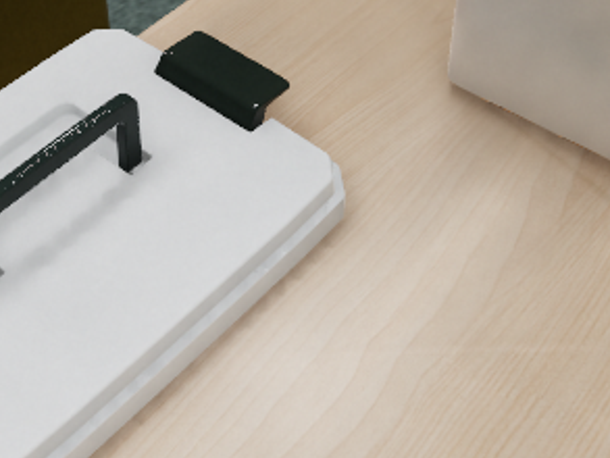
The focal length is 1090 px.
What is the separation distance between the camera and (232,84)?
0.543 meters

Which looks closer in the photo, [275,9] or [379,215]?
[379,215]

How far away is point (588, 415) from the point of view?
0.479m

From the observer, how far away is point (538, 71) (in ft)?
1.825

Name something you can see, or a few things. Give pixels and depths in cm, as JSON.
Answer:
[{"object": "white box lid", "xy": [86, 286], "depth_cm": 47.2}]

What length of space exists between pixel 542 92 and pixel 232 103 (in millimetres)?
157

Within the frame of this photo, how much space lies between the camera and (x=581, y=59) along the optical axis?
0.535 meters

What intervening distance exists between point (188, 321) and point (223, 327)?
2.4 cm

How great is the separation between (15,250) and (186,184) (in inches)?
3.41

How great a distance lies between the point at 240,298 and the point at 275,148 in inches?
3.28

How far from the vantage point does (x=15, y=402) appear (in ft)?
1.422

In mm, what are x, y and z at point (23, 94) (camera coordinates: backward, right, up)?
(-546, -145, 69)

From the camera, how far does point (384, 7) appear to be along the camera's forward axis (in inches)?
25.41

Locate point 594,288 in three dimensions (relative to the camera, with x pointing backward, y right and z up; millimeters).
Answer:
(-521, 131, -26)

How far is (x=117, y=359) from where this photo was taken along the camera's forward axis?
0.449 metres

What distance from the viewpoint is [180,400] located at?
0.470 metres
